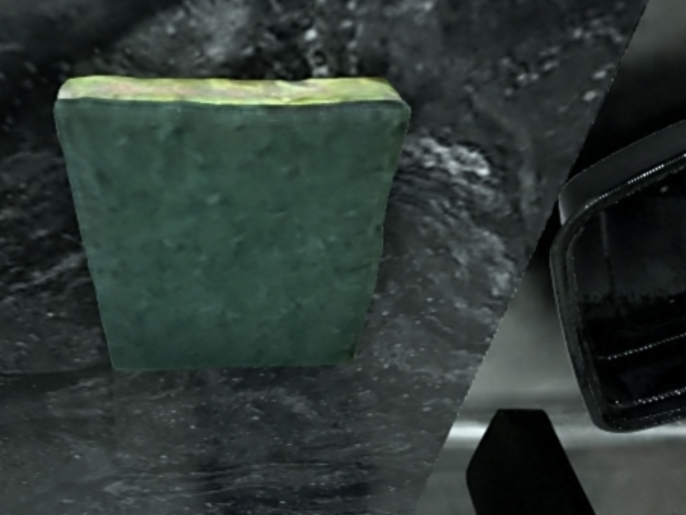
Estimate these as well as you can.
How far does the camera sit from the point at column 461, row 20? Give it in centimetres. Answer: 12.9 cm
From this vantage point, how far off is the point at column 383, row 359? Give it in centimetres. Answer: 19.1 cm
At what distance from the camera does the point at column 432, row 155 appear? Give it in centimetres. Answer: 14.7 cm
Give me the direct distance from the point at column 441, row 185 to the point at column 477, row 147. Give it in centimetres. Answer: 1.2 cm
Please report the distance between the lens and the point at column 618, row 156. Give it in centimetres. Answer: 32.7 cm
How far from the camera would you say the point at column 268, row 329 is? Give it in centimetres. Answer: 15.0 cm
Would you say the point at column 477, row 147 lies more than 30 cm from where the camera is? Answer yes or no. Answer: No
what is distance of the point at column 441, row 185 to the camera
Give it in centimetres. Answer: 15.3 cm
